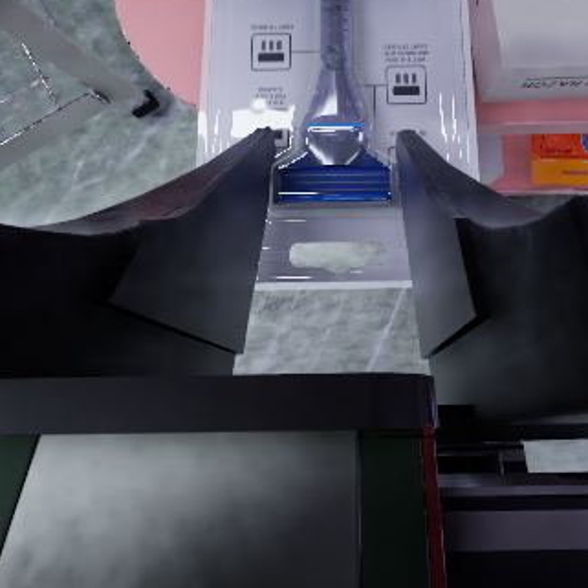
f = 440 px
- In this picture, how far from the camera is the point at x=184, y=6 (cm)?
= 18.2
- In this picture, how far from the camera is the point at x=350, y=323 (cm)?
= 37.1
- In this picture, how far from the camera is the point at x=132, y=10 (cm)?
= 18.6
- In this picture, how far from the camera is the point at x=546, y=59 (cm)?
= 12.9
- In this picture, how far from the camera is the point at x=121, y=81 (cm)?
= 32.9
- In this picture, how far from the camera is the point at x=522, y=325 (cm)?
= 4.7
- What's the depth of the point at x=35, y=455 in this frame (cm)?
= 3.5
